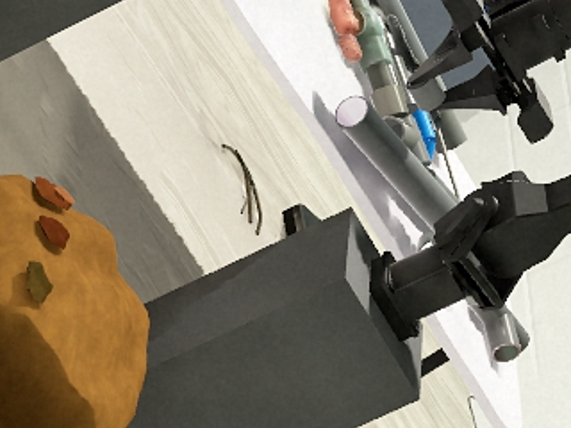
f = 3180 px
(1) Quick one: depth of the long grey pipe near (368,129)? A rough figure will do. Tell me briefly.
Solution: Approximately 3.0m.
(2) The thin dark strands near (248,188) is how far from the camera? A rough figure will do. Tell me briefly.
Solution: Roughly 3.6m from the viewpoint.
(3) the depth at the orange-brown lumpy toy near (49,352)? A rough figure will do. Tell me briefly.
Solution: Somewhere near 2.6m.
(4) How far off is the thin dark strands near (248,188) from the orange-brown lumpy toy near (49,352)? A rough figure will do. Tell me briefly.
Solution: I get 1.0m.
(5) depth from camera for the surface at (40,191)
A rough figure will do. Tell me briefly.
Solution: About 2.7m from the camera.
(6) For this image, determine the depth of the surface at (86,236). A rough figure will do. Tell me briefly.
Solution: 2.8m, roughly.
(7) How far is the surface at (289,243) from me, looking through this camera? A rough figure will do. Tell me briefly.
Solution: It's about 2.9m away.
